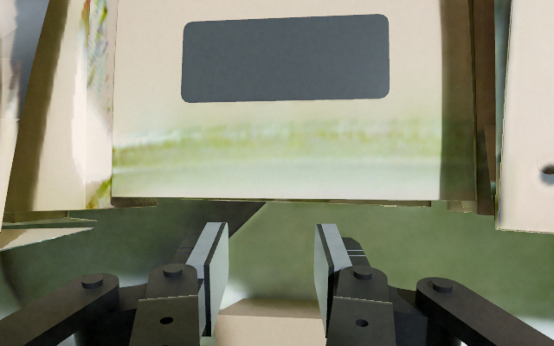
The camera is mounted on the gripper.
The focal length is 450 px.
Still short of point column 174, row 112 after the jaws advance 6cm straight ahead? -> Nope
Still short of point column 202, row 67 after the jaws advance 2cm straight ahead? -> Yep
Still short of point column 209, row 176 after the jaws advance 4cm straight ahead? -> Nope
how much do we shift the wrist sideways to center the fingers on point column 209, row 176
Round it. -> 2cm left
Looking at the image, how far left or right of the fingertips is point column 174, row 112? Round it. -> 4cm left
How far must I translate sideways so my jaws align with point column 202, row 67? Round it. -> 3cm left
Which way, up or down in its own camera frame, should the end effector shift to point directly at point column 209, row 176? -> Up
